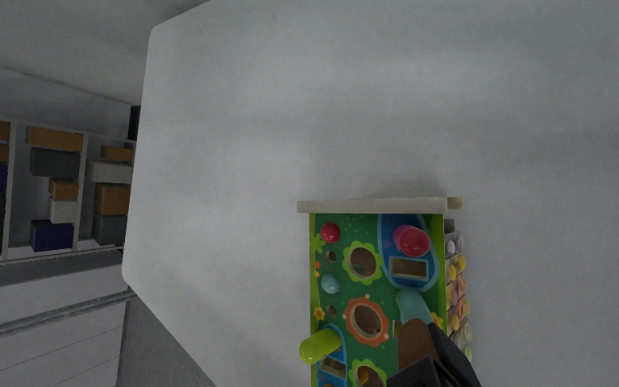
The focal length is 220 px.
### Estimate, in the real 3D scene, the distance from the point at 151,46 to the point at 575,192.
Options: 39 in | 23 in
39 in

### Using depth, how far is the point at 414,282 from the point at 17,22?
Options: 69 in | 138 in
69 in

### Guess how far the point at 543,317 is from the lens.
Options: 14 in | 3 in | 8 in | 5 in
8 in

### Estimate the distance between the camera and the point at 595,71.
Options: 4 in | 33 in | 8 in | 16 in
8 in

